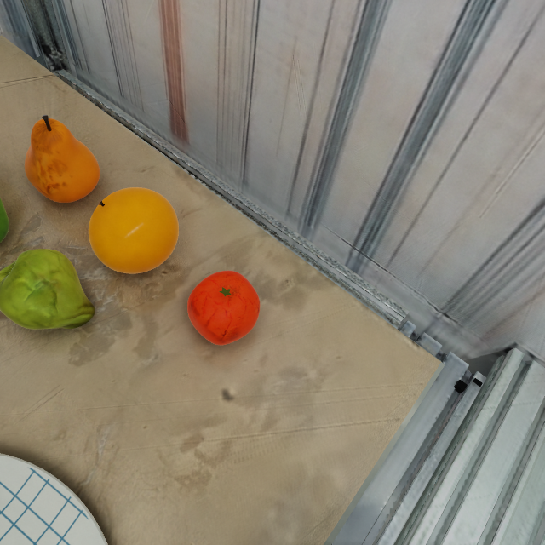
What's the z-distance of the yellow-orange round fruit at pixel (x=117, y=239) from the camera? Round it.
35 centimeters

The orange-red round fruit at pixel (x=235, y=301) — how wide is it in reality? Round it.
6 centimeters

Can I get the width of the yellow-orange round fruit at pixel (x=117, y=239)? Round it.
7 centimeters

What distance is there between the yellow-green fruit at pixel (x=48, y=282) and the orange pear at pixel (x=66, y=161)? Round it.
13 centimeters

